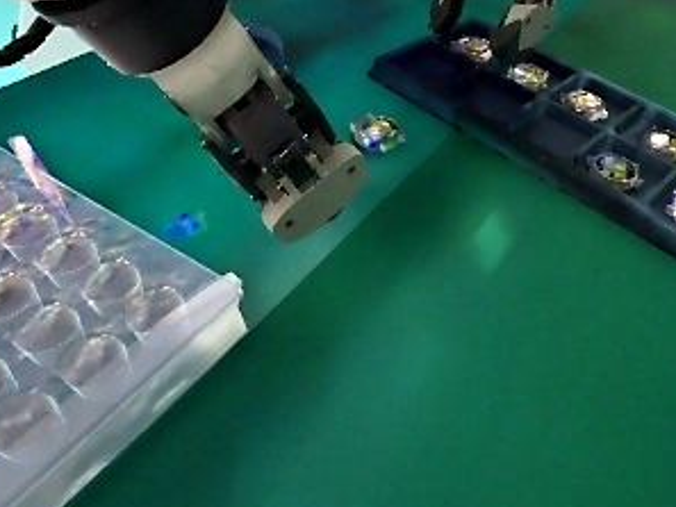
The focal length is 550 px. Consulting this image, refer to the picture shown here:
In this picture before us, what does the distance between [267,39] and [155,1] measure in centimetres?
37.9

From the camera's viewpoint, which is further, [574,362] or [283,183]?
[574,362]

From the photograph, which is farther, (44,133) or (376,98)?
(376,98)

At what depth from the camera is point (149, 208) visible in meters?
0.397

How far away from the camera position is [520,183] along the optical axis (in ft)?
1.381

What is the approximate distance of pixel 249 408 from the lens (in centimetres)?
29.1

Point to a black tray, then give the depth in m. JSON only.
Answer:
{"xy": [531, 133], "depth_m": 0.463}

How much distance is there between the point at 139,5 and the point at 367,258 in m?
0.209

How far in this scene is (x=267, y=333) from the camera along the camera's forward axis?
1.062ft

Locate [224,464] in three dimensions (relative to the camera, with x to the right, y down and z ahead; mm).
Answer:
(-54, 104, 270)

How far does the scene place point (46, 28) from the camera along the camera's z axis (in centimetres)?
25.6

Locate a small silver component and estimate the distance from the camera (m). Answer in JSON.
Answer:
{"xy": [581, 105], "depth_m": 0.478}

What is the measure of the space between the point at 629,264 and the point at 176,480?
12.29 inches

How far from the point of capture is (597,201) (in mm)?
396

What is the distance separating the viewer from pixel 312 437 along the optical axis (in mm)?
278

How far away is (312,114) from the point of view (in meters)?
0.250

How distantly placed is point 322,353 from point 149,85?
1.034 ft

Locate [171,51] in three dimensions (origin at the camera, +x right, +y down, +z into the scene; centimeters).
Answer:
(-5.7, -7.1, 20.8)

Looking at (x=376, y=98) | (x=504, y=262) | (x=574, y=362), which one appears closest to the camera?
(x=574, y=362)
